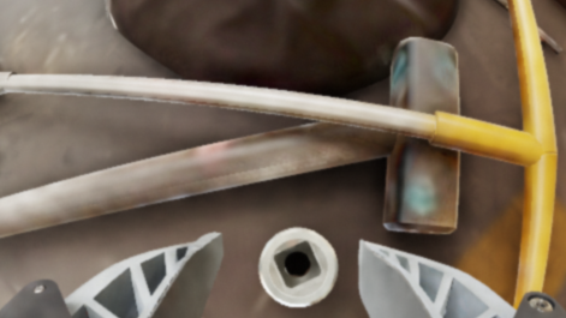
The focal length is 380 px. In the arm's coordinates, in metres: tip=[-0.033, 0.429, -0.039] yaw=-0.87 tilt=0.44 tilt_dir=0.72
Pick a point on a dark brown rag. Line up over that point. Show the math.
Dark brown rag: pixel (296, 19)
Going straight down, the gripper lands at: (289, 262)
Gap right in the picture ≈ 0.002 m
Gap up in the picture ≈ 0.091 m
Picture right, in the arm's axes = (cos(yaw), sin(yaw)) = (cos(-0.87), sin(-0.87)) = (0.645, -0.764)
Picture up, in the arm's axes = (-sin(yaw), cos(yaw)) = (0.764, 0.645)
Move = gap right × picture right + gap up × picture up = 0.002 × (0.645, -0.764) + 0.091 × (0.764, 0.645) = (0.071, 0.057) m
Goal = tip + move = (-0.033, 0.429) + (0.071, 0.057) = (0.038, 0.486) m
Length of the move = √(0.071² + 0.057²) = 0.091 m
Lined up before moving (within 0.02 m)? 0.091 ≥ 0.02, so no
